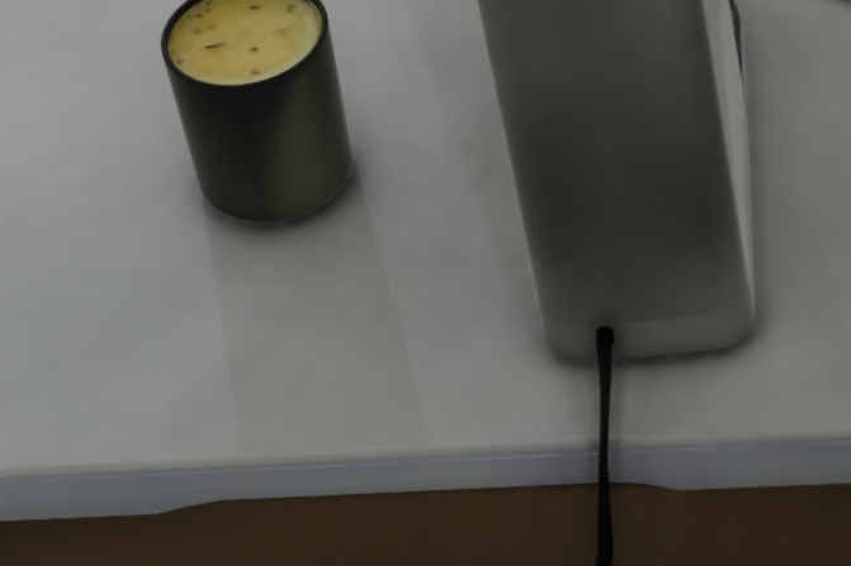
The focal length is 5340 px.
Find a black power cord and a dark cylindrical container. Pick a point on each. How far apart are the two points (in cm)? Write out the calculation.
Black power cord: pixel (604, 530), depth ≈ 265.7 cm
Dark cylindrical container: pixel (243, 45), depth ≈ 280.6 cm
Difference in the image plane ≈ 29.0 cm
Depth difference = 280.6 - 265.7 = 14.9 cm
Distance = √(difference in the image plane² + depth difference²) = √(29.0² + 14.9²) = 32.6 cm
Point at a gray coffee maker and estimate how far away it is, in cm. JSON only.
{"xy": [596, 18], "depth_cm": 256.2}
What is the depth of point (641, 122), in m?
2.600
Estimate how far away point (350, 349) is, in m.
2.747
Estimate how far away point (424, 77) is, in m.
2.903
